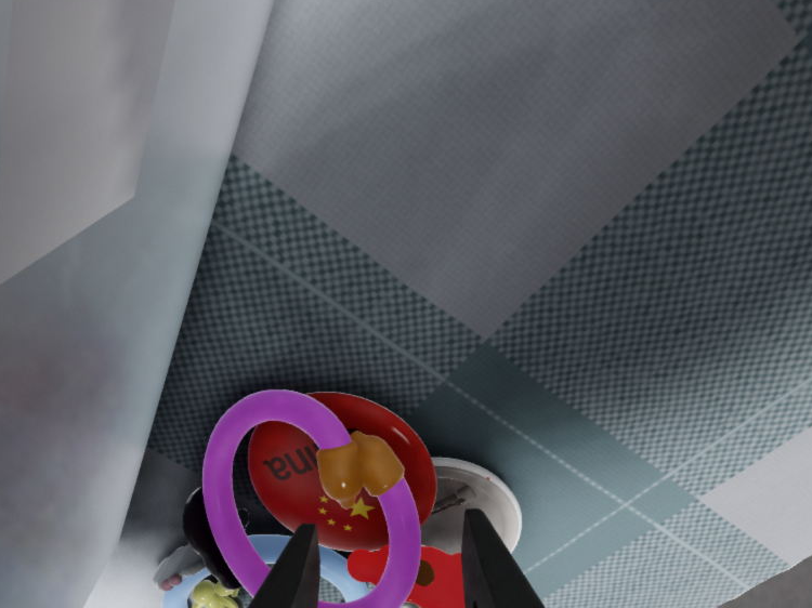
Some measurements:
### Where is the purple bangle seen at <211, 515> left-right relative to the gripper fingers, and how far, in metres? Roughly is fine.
0.04 metres left.

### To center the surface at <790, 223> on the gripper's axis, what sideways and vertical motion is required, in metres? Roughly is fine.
Shift 0.08 metres right and 0.06 metres up.

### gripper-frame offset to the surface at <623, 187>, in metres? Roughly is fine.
Go 0.04 metres right, 0.06 metres up and 0.02 metres forward.

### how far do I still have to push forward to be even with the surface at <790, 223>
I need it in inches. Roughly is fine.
Roughly 1 inch.

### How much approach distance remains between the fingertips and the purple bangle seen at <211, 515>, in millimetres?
Roughly 13 millimetres.

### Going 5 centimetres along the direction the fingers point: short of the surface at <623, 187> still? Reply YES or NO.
NO.

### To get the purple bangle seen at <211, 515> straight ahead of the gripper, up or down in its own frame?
It's down.

